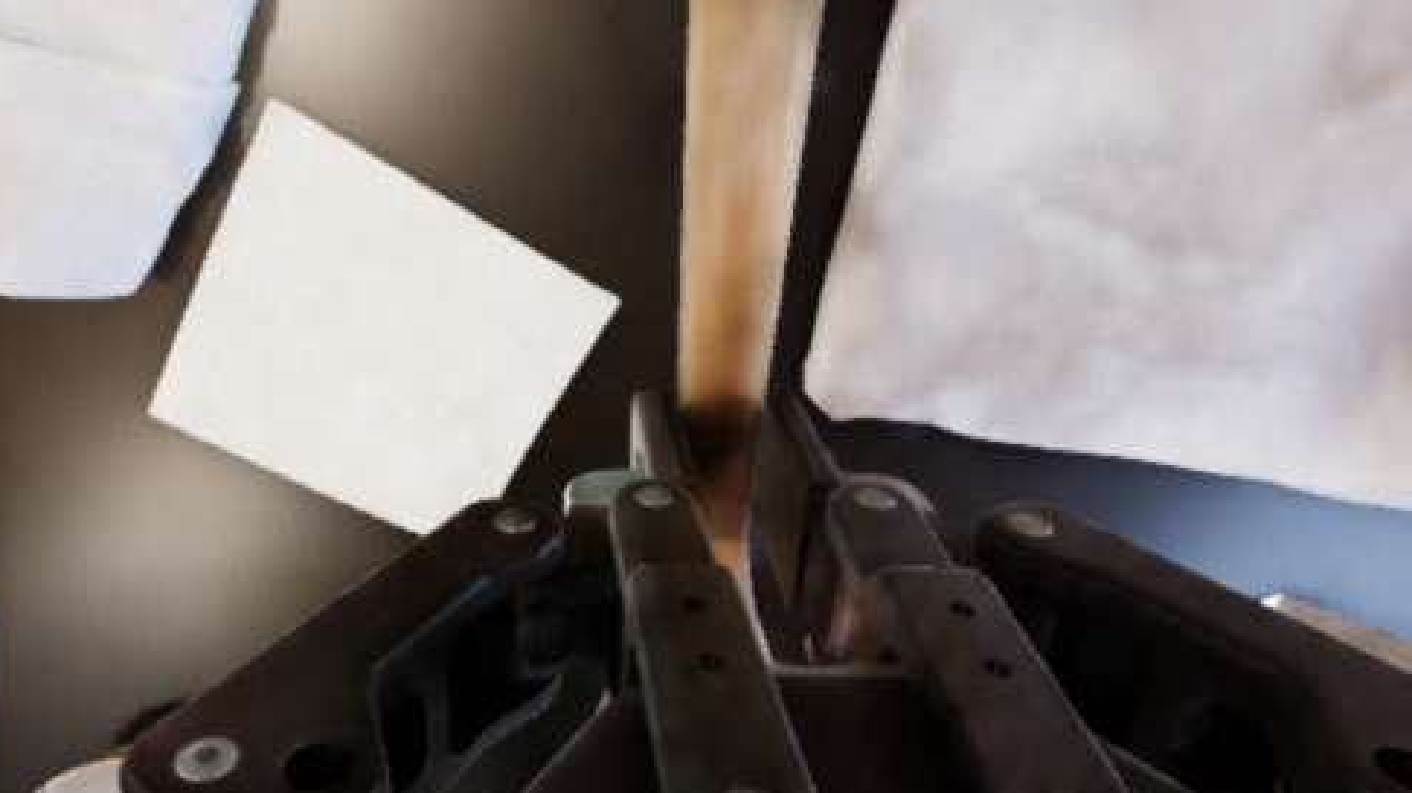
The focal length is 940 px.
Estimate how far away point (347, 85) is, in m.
0.39
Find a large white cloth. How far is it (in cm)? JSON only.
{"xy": [1230, 45], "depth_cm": 35.8}
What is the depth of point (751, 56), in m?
0.14
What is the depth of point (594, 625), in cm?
12.3
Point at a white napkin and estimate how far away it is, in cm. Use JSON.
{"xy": [419, 320], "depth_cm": 42.5}
